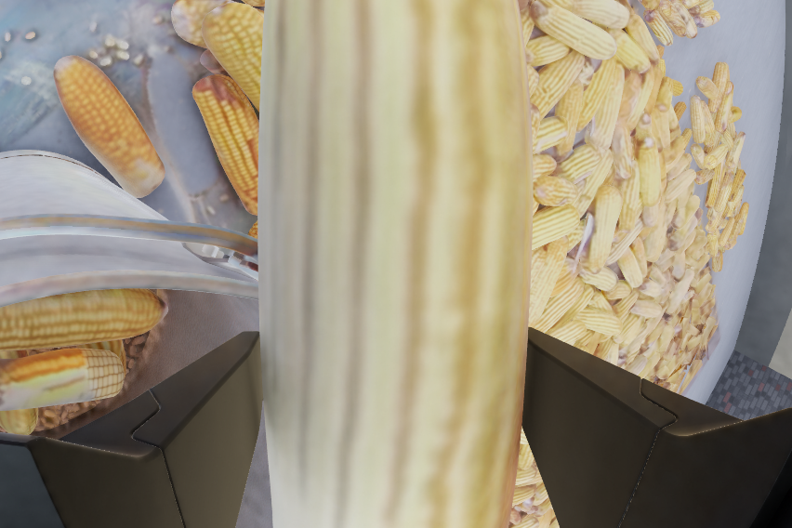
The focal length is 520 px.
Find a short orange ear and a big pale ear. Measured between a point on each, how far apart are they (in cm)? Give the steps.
Short orange ear: pixel (134, 157), depth ≈ 39.9 cm
Big pale ear: pixel (382, 380), depth ≈ 8.1 cm
Offset across the image ≈ 22.6 cm
Depth offset = 39.9 − 8.1 = 31.8 cm
Straight-line distance = √(offset across the image² + depth offset²) = √(22.6² + 31.8²) = 39.0 cm
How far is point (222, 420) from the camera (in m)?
0.079
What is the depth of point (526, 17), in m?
0.612
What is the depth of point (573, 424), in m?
0.079
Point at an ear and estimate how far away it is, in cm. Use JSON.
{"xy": [91, 381], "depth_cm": 38.0}
